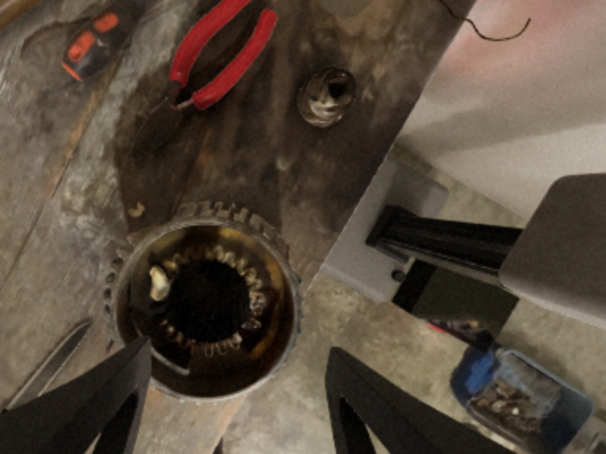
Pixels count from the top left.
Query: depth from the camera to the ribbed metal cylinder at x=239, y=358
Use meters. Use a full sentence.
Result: The distance between the lens and the ribbed metal cylinder at x=239, y=358 is 0.267 meters.
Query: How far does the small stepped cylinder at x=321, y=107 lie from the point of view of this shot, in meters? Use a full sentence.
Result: The small stepped cylinder at x=321, y=107 lies at roughly 0.324 meters from the camera.
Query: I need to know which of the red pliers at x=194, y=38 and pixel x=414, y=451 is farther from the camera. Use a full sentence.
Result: Of the red pliers at x=194, y=38 and pixel x=414, y=451, the one farther from the camera is the red pliers at x=194, y=38.
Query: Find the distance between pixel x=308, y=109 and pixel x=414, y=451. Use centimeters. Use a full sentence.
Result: Pixel x=308, y=109 and pixel x=414, y=451 are 31.3 centimeters apart.
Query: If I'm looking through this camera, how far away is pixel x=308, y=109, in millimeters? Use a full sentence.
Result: From the lens, pixel x=308, y=109 is about 342 millimeters away.
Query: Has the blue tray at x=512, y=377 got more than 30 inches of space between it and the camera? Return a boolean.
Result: true
